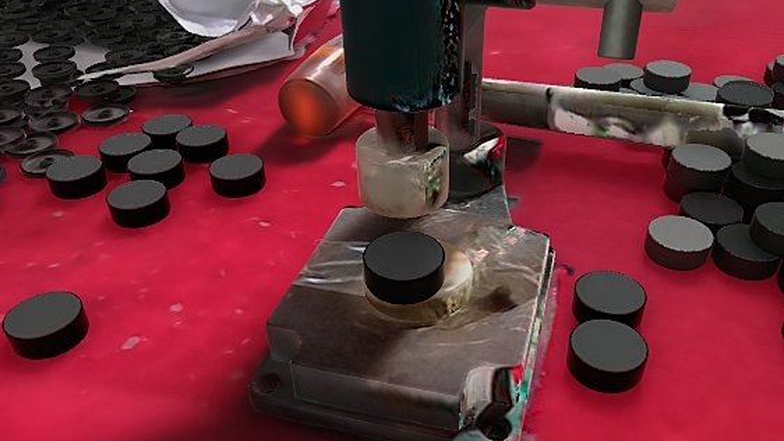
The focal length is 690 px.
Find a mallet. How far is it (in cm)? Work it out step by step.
Pixel: (540, 102)
Opposite edges: (628, 142), (634, 95)
Size in pixels = sqrt((634 - 628)^2 + (142 - 95)^2) = 47 px
Real size ≈ 3.0 cm
Depth = focal length * real size / size in pixels = 690 * 3.0 / 47 = 44.0 cm
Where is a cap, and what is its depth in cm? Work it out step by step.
Pixel: (709, 204)
Opposite edges: (685, 196), (735, 224)
Size in pixels = sqrt((735 - 685)^2 + (224 - 196)^2) = 57 px
Real size ≈ 3.3 cm
Depth = focal length * real size / size in pixels = 690 * 3.3 / 57 = 39.9 cm
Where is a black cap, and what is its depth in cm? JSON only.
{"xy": [130, 212], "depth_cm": 39.8}
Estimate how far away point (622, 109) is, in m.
0.44
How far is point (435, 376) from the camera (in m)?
0.27
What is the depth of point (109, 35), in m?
0.64
